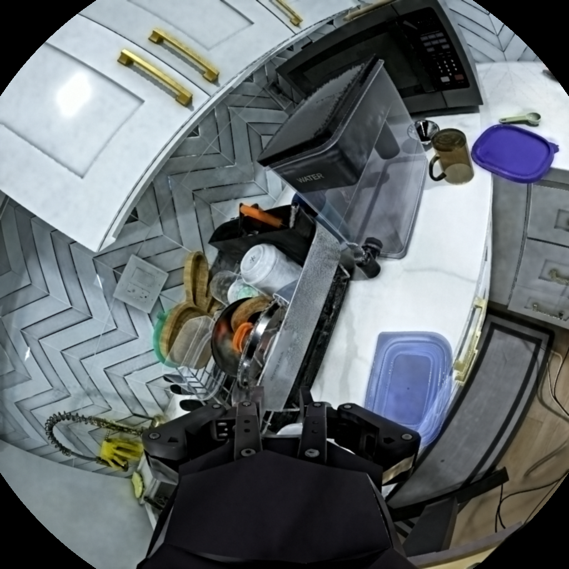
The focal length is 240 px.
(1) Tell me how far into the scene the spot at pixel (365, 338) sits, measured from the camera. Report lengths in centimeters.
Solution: Somewhere near 34.9 cm.
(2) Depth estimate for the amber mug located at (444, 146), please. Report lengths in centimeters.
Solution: 27.9 cm, roughly.
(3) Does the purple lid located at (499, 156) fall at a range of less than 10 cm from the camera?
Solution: No
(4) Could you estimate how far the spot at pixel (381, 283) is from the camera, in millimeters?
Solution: Its depth is about 372 mm.
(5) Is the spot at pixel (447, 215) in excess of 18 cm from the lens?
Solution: Yes
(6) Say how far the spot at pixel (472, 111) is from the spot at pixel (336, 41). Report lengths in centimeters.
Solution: It comes to 38.8 cm.
